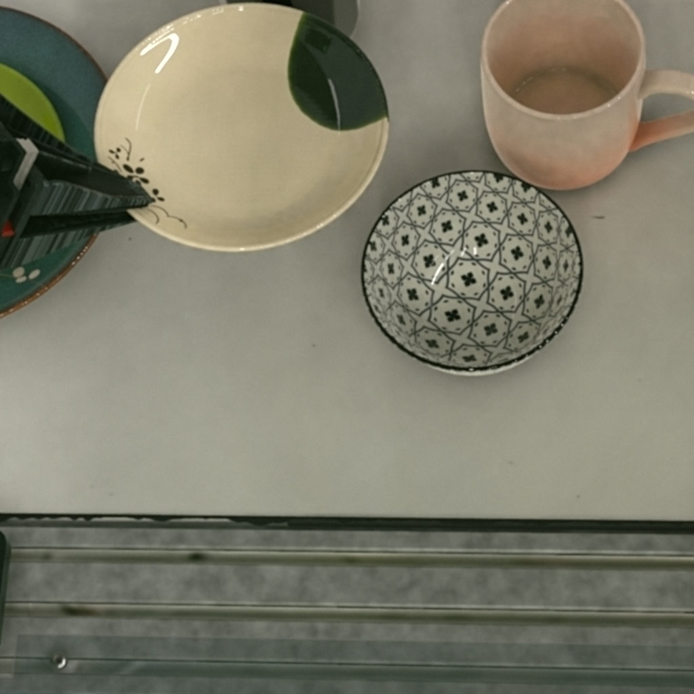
Query: Work out how far the pink mug at pixel 579,62 is from the camera's viewpoint. Use mm.
Result: Approximately 1051 millimetres
Query: Camera-to-cream plate at pixel 296,141 range in mm?
Result: Approximately 942 millimetres
Query: Give me the range from the camera to the spot at 173,609. Use mm.
Result: Approximately 970 millimetres
Query: What's the 3D distance the pink mug at pixel 579,62 to the spot at 167,461 in mm?
Result: Approximately 327 millimetres
Query: Give me the direct distance from the spot at 173,609 to the cream plate at pixel 296,141. Use mm.
Result: Approximately 254 millimetres
Query: Say the depth of the spot at 167,461. Use mm.
Result: Approximately 998 millimetres
